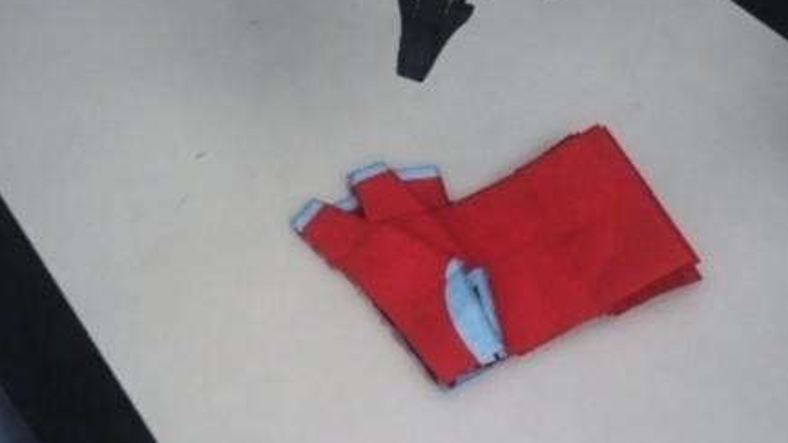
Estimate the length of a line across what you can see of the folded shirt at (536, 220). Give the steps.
Real size ≈ 25.2 cm
Edges: (366, 296), (641, 175)
Size in pixels = √((641 − 366)² + (296 − 175)²) = 300 px
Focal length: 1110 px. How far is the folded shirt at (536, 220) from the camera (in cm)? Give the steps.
Distance = focal length × real size / size in pixels = 1110 × 25.2 / 300 = 93.2 cm
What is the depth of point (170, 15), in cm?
118.6
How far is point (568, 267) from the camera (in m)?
0.927
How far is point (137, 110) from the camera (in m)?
1.116
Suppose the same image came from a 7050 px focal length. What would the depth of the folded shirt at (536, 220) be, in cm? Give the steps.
Distance = focal length × real size / size in pixels = 7050 × 25.2 / 300 = 592.2 cm
